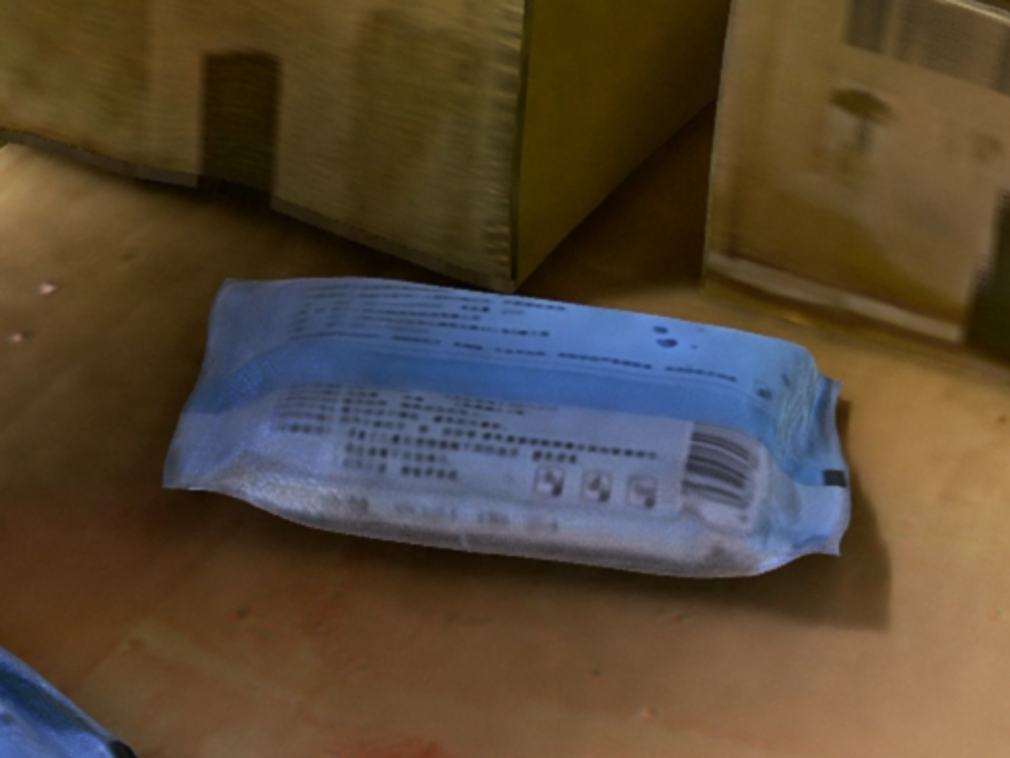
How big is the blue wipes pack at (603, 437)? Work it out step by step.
Physical size ≈ 12.3 cm
Edges: (195, 384), (848, 470)
Apparent size = √((848 − 195)² + (470 − 384)²) = 659 px
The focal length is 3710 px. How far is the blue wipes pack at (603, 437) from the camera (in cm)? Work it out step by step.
Depth = focal length × physical size ÷ apparent size = 3710 × 12.3 ÷ 659 = 69.2 cm
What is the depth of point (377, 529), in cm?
67.0
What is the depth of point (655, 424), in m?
0.675
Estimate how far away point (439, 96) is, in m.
0.736
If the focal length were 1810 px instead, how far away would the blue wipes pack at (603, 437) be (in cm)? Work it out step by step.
Depth = focal length × physical size ÷ apparent size = 1810 × 12.3 ÷ 659 = 33.8 cm
